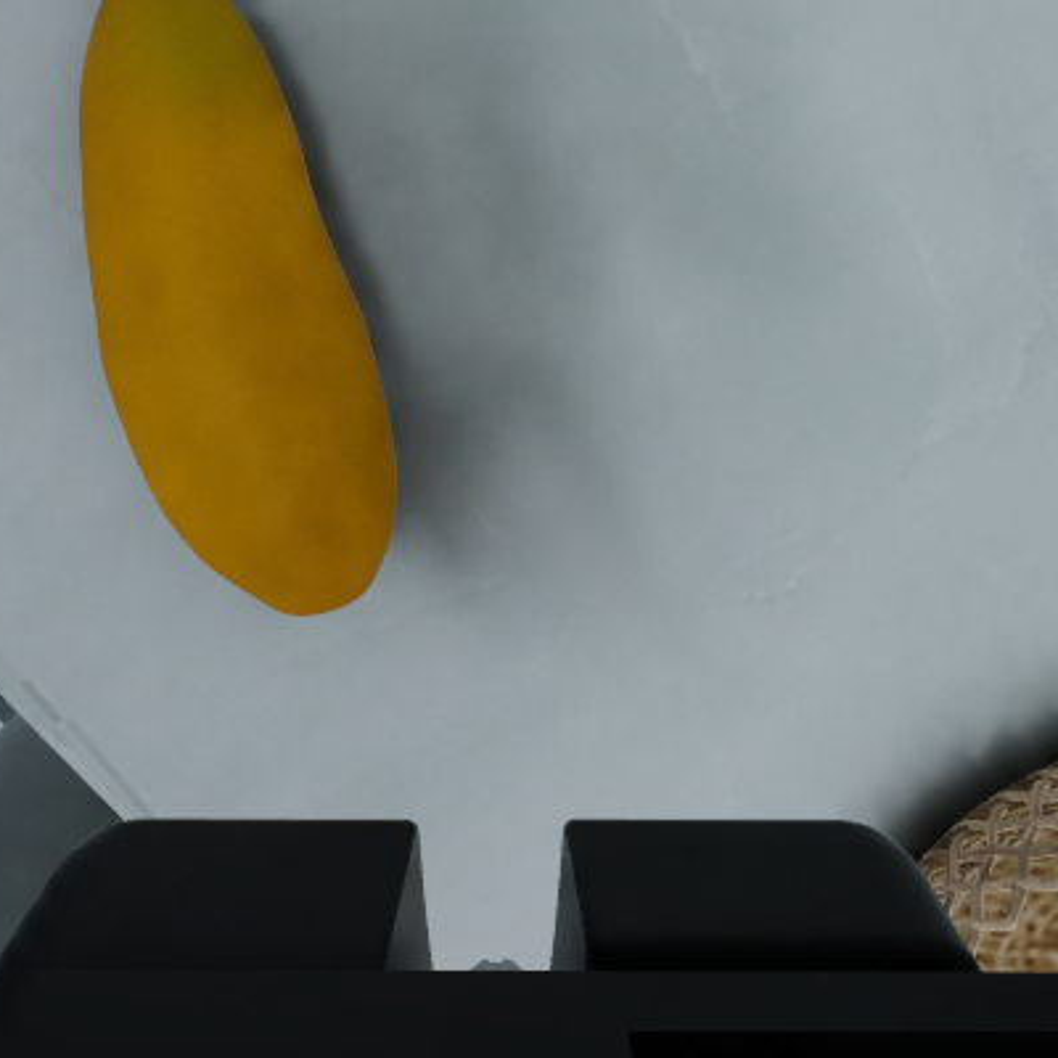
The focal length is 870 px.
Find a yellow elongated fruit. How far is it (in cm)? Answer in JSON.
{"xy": [223, 408], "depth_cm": 17.3}
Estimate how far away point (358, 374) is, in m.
0.190
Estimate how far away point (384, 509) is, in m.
0.198
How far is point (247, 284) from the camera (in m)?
0.173
